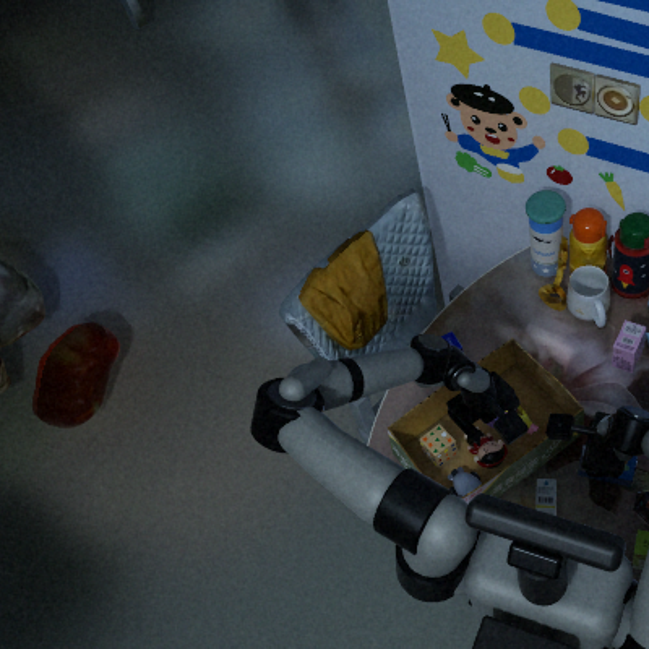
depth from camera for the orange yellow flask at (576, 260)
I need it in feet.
About 6 ft.
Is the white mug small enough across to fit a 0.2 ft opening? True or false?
False.
